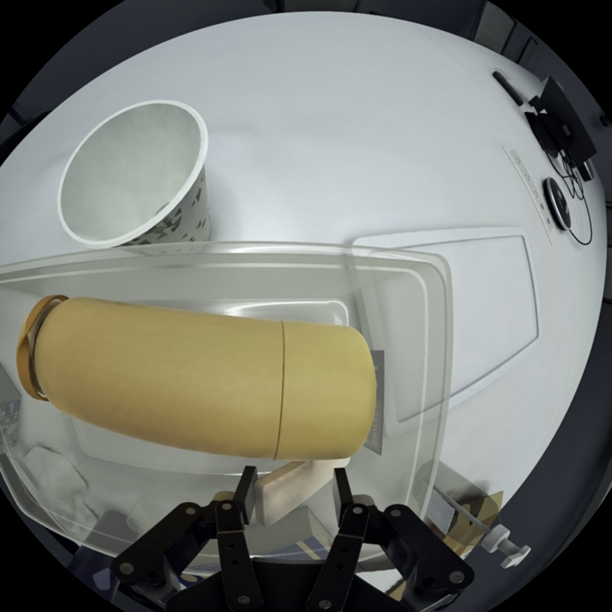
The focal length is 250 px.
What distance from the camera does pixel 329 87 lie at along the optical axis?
22.3 cm

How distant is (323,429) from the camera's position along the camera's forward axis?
110mm

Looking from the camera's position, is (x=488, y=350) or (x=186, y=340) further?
(x=488, y=350)

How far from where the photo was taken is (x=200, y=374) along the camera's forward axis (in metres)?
0.104

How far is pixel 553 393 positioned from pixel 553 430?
13.3cm

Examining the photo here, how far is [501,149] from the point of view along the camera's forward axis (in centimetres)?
29.3

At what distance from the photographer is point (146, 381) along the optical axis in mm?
96

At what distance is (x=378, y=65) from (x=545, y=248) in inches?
17.69

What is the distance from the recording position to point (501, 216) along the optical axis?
0.891ft

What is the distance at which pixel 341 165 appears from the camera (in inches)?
8.64

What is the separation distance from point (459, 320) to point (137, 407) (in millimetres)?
285

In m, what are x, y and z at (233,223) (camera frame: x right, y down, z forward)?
(-0.063, -0.071, 0.197)

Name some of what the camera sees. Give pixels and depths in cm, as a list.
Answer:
- paper cup (106,188): 10.9 cm
- yellow cylinder (304,410): 10.8 cm
- black round speaker puck (560,216): 30.3 cm
- clear pump bottle (479,517): 11.9 cm

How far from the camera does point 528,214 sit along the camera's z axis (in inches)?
11.64

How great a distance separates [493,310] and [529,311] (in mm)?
111

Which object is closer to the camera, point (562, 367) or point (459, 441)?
point (459, 441)

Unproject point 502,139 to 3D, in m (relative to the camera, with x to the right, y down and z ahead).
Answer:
(0.402, -0.340, 0.301)

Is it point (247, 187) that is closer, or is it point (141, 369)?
point (141, 369)
